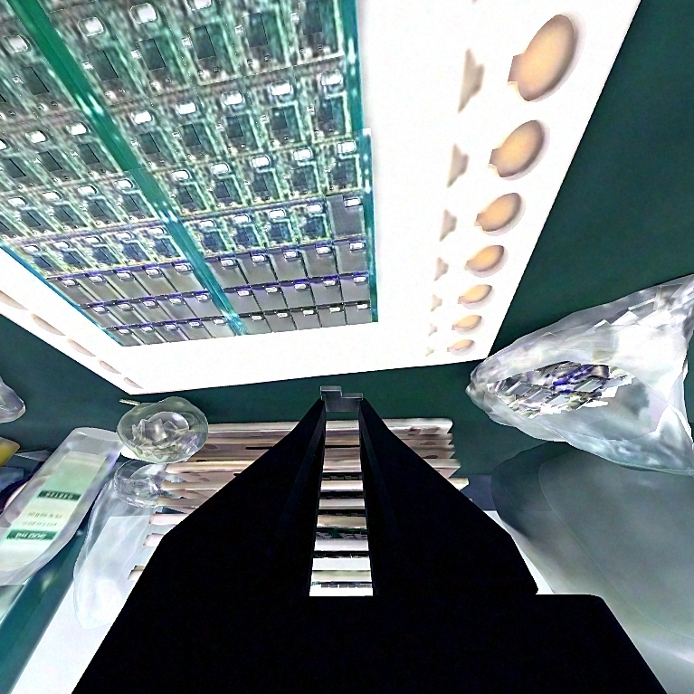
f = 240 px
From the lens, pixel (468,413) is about 33 centimeters away.
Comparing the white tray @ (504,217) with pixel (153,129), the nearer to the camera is pixel (153,129).
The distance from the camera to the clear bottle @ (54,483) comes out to 30 centimeters.
